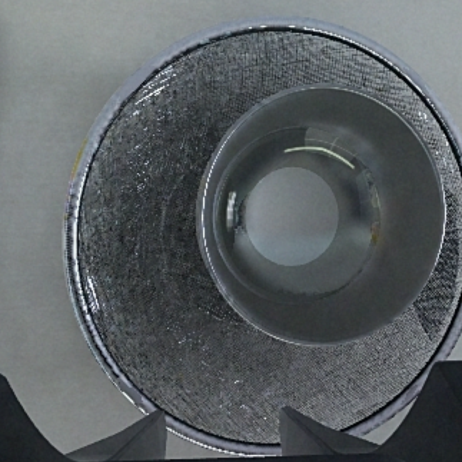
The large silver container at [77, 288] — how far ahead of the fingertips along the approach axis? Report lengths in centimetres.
7.7
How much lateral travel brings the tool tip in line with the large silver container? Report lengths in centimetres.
left by 6.4
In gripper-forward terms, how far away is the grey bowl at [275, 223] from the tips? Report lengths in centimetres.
14.6
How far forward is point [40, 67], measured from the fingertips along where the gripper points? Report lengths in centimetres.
19.6
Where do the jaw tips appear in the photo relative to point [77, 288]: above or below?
below
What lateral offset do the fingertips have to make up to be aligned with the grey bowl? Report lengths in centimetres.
right by 3.3
